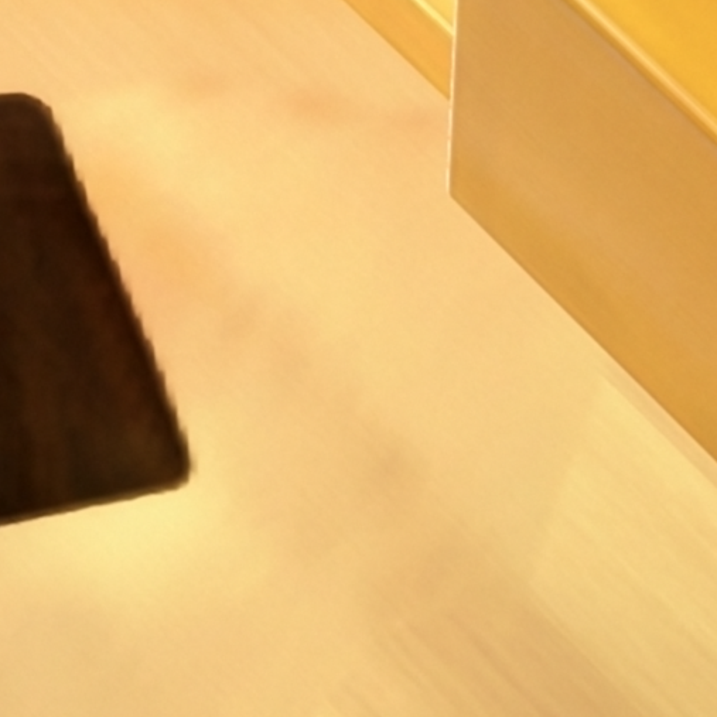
<question>Work out how far the spot at pixel <531, 54> is from the camera's viewpoint. Use metres. No need to be exact. Leave out the unit.</question>
<answer>0.34</answer>
<question>If I'm looking through this camera, how far away is the spot at pixel <515, 246>? Use metres. No need to be exact. Leave out the unit.</question>
<answer>0.38</answer>
<question>What depth does the camera see the spot at pixel <676, 96> at? Use metres. No need to be exact. Leave out the unit.</question>
<answer>0.31</answer>
